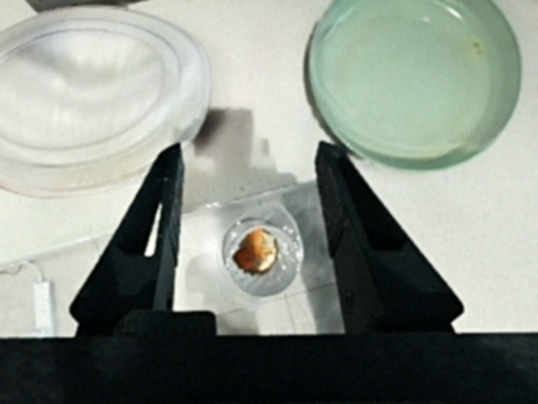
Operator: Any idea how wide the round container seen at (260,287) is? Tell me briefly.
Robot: Maybe 24.0 centimeters.
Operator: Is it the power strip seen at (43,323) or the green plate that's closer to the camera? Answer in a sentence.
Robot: I'd say the green plate.
